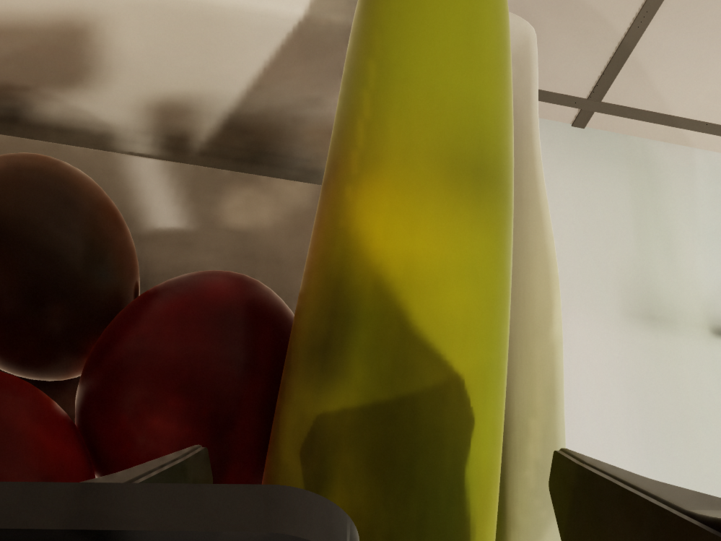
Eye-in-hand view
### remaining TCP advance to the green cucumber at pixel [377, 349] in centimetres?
Still 3.7 centimetres.

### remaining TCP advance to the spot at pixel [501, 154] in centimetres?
Still 9.7 centimetres.

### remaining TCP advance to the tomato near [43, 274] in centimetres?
Still 9.2 centimetres.

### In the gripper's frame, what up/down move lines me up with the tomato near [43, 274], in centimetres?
Go 2.2 centimetres down.

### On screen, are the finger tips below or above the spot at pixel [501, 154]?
In the photo, the finger tips are below the spot at pixel [501, 154].

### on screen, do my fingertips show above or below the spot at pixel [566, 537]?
In the image, the fingertips are above the spot at pixel [566, 537].

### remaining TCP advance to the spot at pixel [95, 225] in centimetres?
Still 11.4 centimetres.

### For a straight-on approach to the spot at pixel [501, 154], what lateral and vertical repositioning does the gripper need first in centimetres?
Go 3.8 centimetres right and 2.5 centimetres up.

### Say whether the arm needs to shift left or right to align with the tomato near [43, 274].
Left.

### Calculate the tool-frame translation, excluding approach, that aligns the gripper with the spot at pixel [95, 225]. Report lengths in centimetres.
Move 10.2 centimetres left and 1.6 centimetres down.

